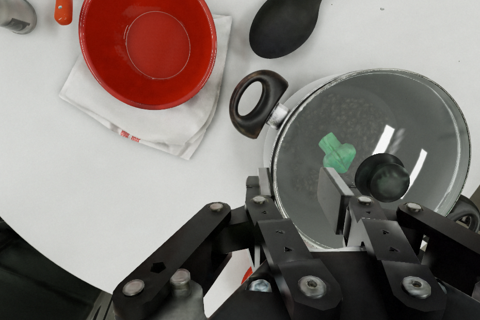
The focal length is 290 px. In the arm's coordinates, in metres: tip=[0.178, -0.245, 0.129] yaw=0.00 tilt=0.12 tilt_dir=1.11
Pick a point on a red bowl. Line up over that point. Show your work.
Red bowl: pixel (167, 63)
Where the gripper would land: (258, 130)
Error right in the image ≈ -0.119 m
Error up in the image ≈ 0.080 m
Image right, in the arm's axes = (cos(yaw), sin(yaw)) = (cos(0.00), sin(0.00)) = (1.000, 0.000)
Image up, in the arm's axes = (-sin(yaw), cos(yaw)) = (0.000, 1.000)
Move = error right × image right + error up × image up = -0.119 × (1.000, 0.000) + 0.080 × (0.000, 1.000) = (-0.119, 0.080) m
New position = tip + move = (0.178, -0.245) + (-0.119, 0.080) = (0.059, -0.165) m
Length of the move = √((-0.119)² + 0.080²) = 0.143 m
Lined up before moving (within 0.02 m)? 0.143 ≥ 0.02, so no
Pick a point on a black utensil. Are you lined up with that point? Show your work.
Black utensil: pixel (273, 22)
Where the gripper would land: (258, 130)
Error right in the image ≈ 0.029 m
Error up in the image ≈ 0.133 m
Image right, in the arm's axes = (cos(yaw), sin(yaw)) = (cos(0.00), sin(0.00)) = (1.000, 0.000)
Image up, in the arm's axes = (-sin(yaw), cos(yaw)) = (0.000, 1.000)
Move = error right × image right + error up × image up = 0.029 × (1.000, 0.000) + 0.133 × (0.000, 1.000) = (0.029, 0.133) m
New position = tip + move = (0.178, -0.245) + (0.029, 0.133) = (0.207, -0.112) m
Length of the move = √(0.029² + 0.133²) = 0.136 m
Lined up (within 0.02 m)? 0.136 ≥ 0.02, so no
